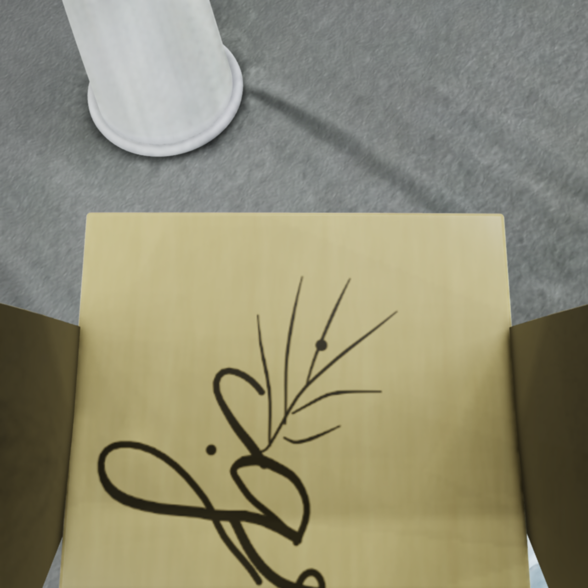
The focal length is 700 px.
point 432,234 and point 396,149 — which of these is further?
point 396,149

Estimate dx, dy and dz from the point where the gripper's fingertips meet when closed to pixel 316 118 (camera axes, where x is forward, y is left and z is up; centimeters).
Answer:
(31.0, -1.4, 10.9)

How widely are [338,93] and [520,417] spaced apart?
0.357m

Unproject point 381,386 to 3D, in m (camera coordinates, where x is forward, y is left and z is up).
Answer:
(0.080, -0.010, -0.010)

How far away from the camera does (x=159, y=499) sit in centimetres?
7.7

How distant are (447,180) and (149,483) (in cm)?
33.2

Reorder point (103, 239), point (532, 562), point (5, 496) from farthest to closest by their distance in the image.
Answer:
point (532, 562)
point (103, 239)
point (5, 496)

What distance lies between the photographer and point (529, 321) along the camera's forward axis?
0.244ft

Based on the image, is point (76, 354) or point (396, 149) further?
point (396, 149)

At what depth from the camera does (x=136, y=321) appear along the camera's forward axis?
81mm

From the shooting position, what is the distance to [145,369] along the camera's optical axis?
0.080m

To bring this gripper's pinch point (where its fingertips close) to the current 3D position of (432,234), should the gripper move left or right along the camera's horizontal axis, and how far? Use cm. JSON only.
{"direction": "right", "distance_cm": 1.8}

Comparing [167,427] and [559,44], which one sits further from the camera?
[559,44]

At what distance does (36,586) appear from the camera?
70 millimetres

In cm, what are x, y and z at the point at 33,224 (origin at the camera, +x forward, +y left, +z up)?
(38.0, 14.1, 3.7)

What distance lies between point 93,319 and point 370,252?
33mm

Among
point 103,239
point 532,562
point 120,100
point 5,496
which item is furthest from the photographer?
point 120,100

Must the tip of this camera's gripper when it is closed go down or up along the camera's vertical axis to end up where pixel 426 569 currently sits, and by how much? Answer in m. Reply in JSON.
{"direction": "down", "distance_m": 0.021}

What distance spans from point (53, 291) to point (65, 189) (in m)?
0.062

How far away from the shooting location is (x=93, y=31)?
1.060 feet

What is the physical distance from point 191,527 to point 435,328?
0.035 metres

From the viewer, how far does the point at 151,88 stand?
351 mm

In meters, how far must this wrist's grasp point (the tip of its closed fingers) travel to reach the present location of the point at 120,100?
0.305

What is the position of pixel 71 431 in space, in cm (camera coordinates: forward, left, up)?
(7.8, 2.5, -1.5)

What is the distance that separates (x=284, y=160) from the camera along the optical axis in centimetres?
39.3

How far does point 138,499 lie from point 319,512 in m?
0.020

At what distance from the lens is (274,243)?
83 millimetres
